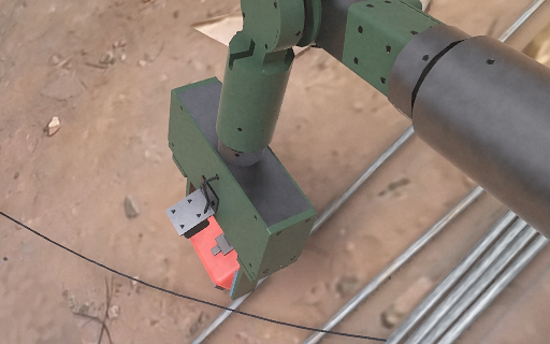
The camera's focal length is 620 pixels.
Tell me the distance from the camera to the loose rebar bar at column 480, row 246. Report lengths in mm.
533 mm
For this image, determine the depth of the spot at column 259, row 186. Report lengths in mm.
457 mm
Estimate depth: the spot at column 100, row 284. Report lengths in mm.
649 mm
Estimate the camera's range to the spot at column 188, row 108. Report lengths in mm.
492 mm
Tell me which of the spot at column 133, row 38 and the spot at column 347, row 73 sits nearer to the lens.
the spot at column 347, row 73
i need the depth for the spot at column 358, row 124
Report lengths in mm.
626 mm
Depth estimate for the spot at column 95, row 22, please. Report lengths in mm.
789 mm
